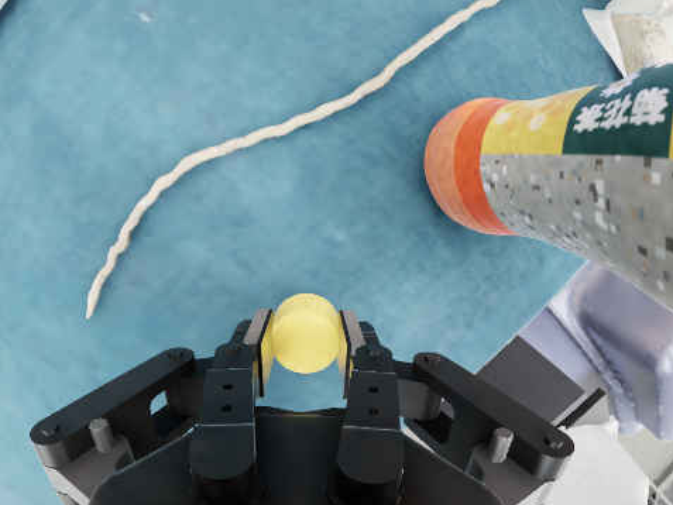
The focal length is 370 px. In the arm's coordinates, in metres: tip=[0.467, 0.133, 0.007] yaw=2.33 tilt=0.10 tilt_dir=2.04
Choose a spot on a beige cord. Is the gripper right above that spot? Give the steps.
Beige cord: pixel (462, 14)
Where the gripper would land: (299, 302)
Error right in the picture ≈ 0.083 m
Error up in the picture ≈ 0.160 m
Picture right, in the arm's axes = (cos(yaw), sin(yaw)) = (cos(2.33), sin(2.33)) = (-0.688, 0.725)
Picture up, in the arm's axes = (-sin(yaw), cos(yaw)) = (-0.725, -0.688)
Move = error right · picture right + error up · picture up = 0.083 · (-0.688, 0.725) + 0.160 · (-0.725, -0.688) = (-0.173, -0.050) m
Target = tip + move = (0.467, 0.133) + (-0.173, -0.050) = (0.294, 0.083) m
Length of the move = √((-0.173)² + (-0.050)²) = 0.180 m
Lined up (within 0.02 m)? 0.180 ≥ 0.02, so no
